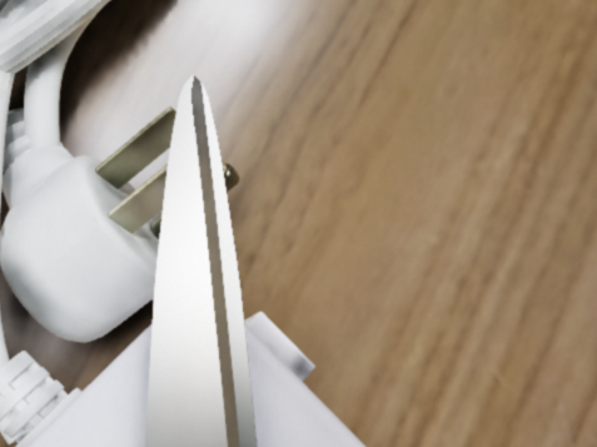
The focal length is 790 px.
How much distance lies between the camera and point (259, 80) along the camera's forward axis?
173 millimetres

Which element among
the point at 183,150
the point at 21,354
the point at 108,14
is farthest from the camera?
the point at 108,14

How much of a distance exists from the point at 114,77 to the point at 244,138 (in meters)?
0.03

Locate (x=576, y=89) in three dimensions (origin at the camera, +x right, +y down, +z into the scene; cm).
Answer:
(6.2, -3.0, 18.4)

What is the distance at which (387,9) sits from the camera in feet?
0.59

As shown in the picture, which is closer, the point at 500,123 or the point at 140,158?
the point at 140,158

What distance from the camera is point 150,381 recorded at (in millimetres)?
101

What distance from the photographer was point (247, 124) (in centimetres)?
17.1

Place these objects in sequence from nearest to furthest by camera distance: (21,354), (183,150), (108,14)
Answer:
(183,150) < (21,354) < (108,14)

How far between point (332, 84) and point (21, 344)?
0.09m

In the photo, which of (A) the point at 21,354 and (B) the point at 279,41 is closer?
(A) the point at 21,354

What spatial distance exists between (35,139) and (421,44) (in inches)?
3.40

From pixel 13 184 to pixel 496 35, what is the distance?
4.32 inches

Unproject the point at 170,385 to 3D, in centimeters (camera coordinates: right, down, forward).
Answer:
(-1.6, 2.1, 10.1)

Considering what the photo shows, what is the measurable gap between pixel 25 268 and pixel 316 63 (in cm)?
7.8

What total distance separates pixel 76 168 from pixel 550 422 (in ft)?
0.37

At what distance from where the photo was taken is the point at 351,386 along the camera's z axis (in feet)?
0.55

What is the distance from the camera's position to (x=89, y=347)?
0.527 ft

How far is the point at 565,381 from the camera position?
6.95 inches

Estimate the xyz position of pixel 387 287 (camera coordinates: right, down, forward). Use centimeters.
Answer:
(1.9, 1.4, 17.2)

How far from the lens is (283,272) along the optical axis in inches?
6.65

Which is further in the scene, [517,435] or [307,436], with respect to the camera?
[517,435]

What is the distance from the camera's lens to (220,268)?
10.3cm
